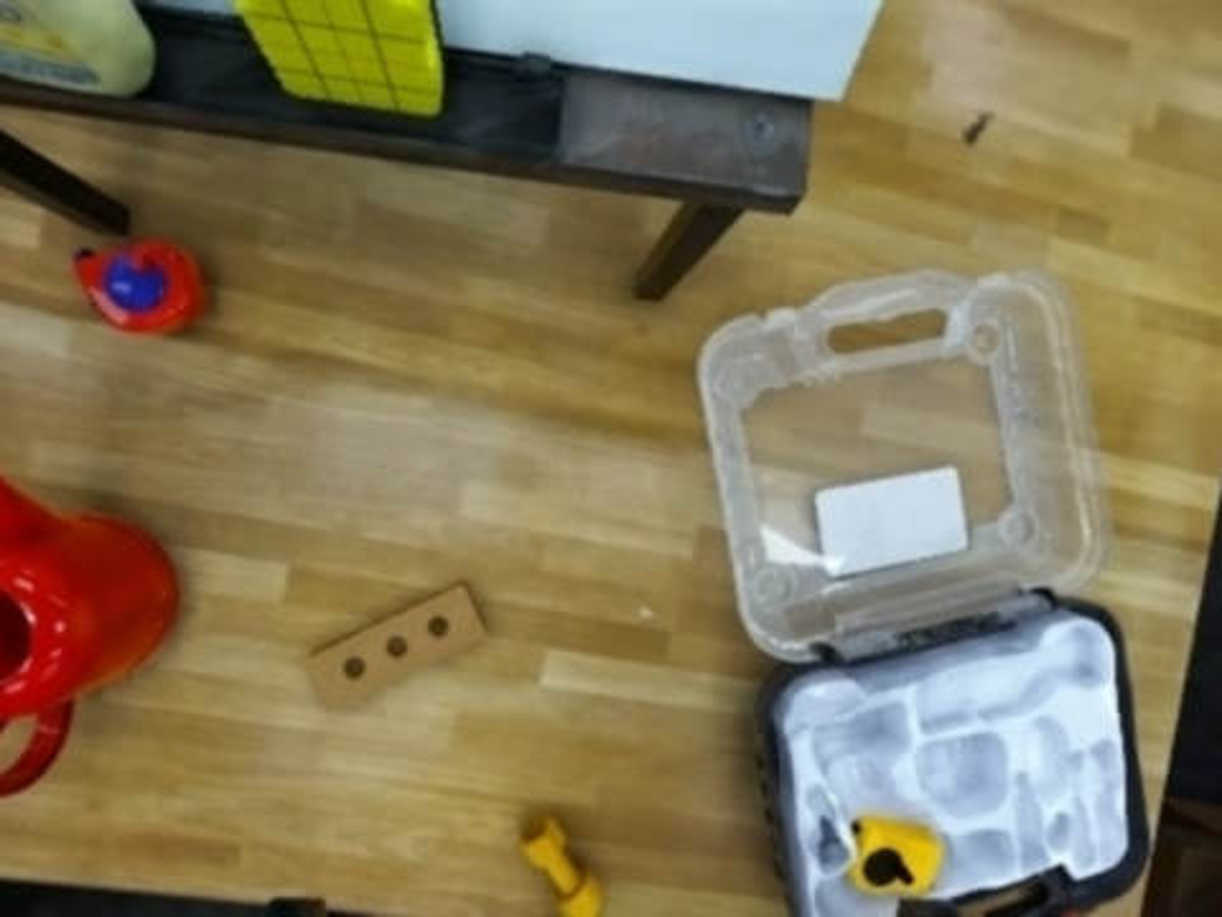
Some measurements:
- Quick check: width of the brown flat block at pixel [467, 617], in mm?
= 43
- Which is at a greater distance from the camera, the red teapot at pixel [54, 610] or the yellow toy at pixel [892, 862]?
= yellow toy
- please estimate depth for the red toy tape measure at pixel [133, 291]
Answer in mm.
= 340
